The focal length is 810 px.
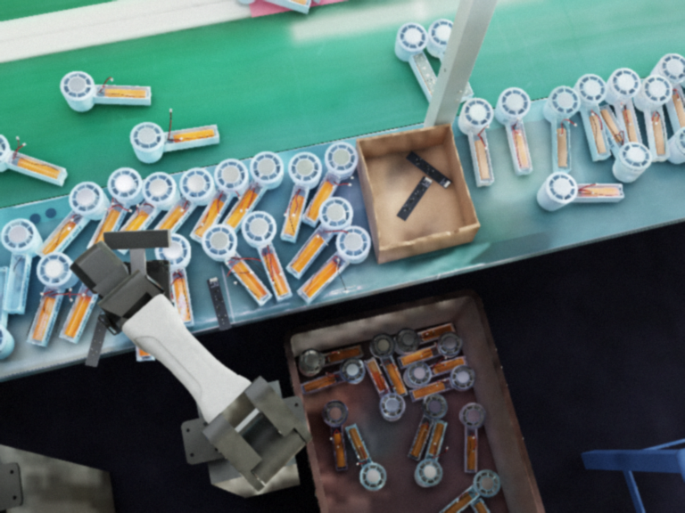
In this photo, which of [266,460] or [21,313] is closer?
[266,460]

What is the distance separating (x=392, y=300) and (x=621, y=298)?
0.636 m

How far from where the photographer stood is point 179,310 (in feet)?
4.471

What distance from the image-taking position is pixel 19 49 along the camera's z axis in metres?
1.532

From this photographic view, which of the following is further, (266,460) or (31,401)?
(31,401)

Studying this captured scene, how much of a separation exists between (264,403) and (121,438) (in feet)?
4.234

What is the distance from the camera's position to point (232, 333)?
216.9 cm

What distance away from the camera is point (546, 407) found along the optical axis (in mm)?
2143

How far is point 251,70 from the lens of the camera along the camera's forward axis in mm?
1544

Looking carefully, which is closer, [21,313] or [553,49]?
[21,313]

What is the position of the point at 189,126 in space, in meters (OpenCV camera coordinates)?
(-0.283, -0.240, 1.502)

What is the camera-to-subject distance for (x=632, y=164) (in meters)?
1.451

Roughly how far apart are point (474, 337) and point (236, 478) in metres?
0.691

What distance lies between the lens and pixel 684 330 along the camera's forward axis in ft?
7.298

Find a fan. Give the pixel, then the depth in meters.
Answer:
(448, 337), 1.878 meters

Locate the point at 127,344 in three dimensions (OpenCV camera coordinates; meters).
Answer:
(-0.361, 0.148, 1.368)

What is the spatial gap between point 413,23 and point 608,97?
393 mm

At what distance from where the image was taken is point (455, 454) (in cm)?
185.7
